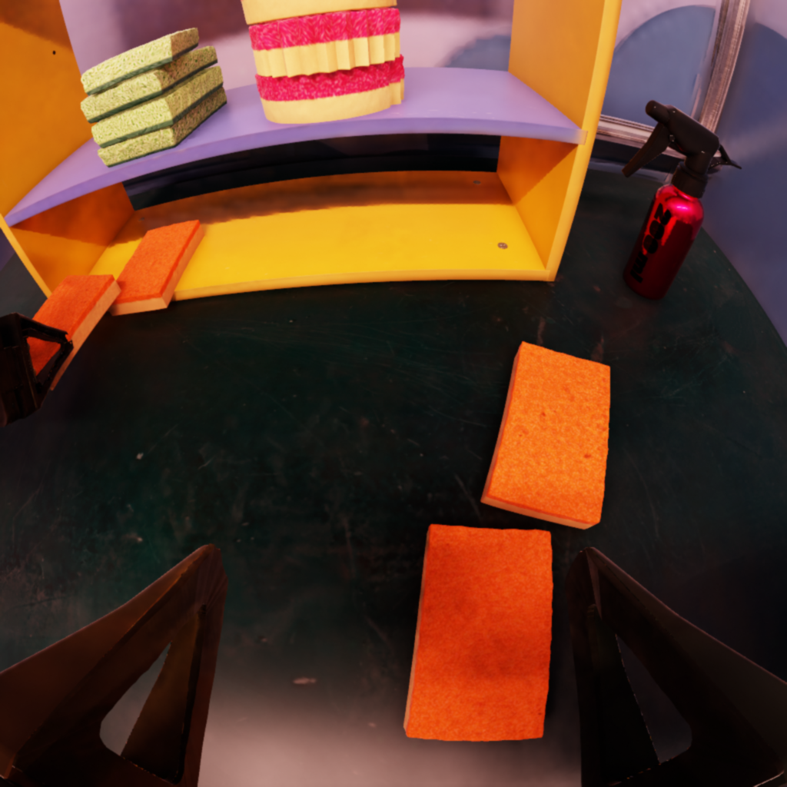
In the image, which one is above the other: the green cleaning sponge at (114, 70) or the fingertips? the green cleaning sponge at (114, 70)
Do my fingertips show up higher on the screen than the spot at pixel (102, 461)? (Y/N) N
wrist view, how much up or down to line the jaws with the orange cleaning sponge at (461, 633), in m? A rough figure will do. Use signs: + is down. 0.10
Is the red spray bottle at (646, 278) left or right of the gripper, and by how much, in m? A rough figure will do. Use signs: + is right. 0.23
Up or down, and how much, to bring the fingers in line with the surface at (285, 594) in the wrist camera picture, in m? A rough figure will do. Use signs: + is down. 0.10
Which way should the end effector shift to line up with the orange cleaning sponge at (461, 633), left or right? right
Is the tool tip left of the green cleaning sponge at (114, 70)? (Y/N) N
